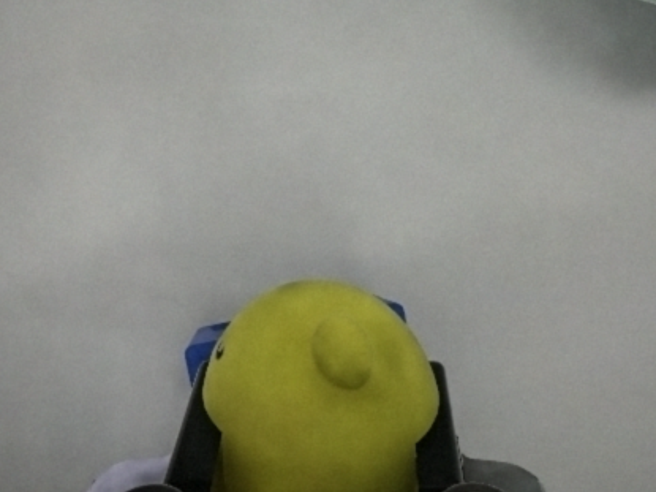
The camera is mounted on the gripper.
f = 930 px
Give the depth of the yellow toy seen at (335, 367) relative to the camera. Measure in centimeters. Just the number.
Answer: 13.5
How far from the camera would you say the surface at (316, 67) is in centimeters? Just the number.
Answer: 27.7
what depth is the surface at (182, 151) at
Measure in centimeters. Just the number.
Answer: 27.3
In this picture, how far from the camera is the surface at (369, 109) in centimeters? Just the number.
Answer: 27.8
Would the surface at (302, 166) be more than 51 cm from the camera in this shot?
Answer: no
